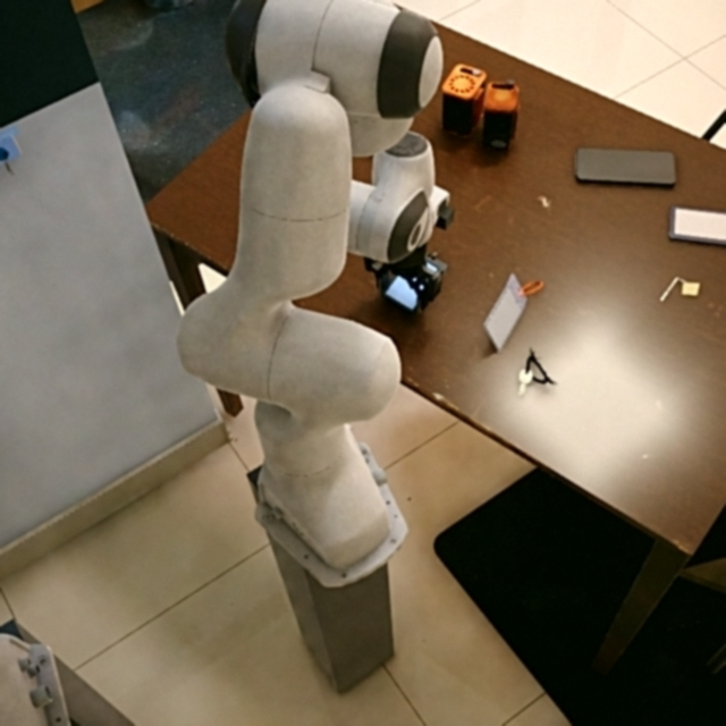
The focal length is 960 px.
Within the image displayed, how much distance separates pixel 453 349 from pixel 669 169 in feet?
1.791

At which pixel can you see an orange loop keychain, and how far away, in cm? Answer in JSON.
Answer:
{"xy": [512, 303], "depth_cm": 156.2}

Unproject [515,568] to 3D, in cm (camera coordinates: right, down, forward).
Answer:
(33.5, 45.2, 211.4)

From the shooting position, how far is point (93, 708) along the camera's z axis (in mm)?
1474

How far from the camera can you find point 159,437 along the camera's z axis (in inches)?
84.59

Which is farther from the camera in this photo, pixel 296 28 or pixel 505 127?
pixel 505 127

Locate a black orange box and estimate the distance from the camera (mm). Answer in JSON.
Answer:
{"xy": [469, 90], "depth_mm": 1728}

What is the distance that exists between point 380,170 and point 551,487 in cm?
113.8

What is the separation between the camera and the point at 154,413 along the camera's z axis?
207.2 centimetres

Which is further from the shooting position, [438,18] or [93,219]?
[438,18]

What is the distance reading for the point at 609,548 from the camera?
2129mm

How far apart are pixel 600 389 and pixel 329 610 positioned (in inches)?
22.13

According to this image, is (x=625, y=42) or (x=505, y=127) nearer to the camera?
(x=505, y=127)

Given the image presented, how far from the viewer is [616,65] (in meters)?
2.957

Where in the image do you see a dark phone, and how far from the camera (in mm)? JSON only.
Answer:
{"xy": [590, 167], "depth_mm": 1736}

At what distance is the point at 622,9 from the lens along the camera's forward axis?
10.147 ft

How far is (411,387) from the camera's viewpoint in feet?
5.054

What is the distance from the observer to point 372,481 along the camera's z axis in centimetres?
126.9

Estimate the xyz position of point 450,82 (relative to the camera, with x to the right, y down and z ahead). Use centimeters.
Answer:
(15.9, -50.7, 173.9)

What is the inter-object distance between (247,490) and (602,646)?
866 millimetres
